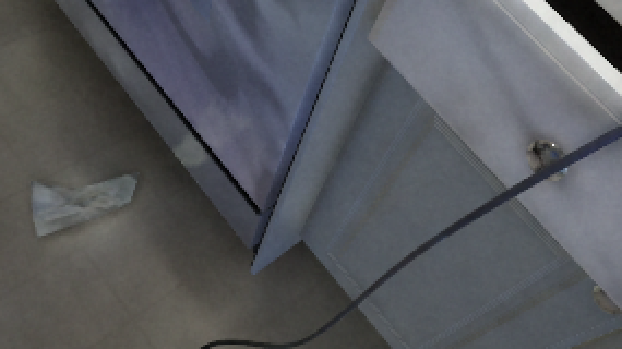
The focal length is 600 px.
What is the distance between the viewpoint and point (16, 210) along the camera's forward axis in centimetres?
113.4

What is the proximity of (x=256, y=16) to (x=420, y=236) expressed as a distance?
0.340 meters

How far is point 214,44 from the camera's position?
738 millimetres

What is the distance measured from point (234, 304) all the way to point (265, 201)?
331mm

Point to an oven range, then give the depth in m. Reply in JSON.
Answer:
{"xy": [151, 94], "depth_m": 1.003}

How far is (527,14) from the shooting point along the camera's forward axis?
0.371 m

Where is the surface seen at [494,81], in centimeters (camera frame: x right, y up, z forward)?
(13.6, 6.9, 42.4)

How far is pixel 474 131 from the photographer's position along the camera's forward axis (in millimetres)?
472

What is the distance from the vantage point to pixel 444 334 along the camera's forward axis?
33.68 inches

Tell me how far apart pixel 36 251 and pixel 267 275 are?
1.270 feet

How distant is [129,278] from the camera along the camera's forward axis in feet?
3.663

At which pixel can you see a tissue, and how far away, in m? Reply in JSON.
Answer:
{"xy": [103, 197], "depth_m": 1.159}

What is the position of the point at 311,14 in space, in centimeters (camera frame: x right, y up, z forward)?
(0.2, 15.1, 55.2)

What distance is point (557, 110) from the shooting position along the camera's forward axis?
0.390m

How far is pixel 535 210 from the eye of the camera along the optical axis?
46.5cm
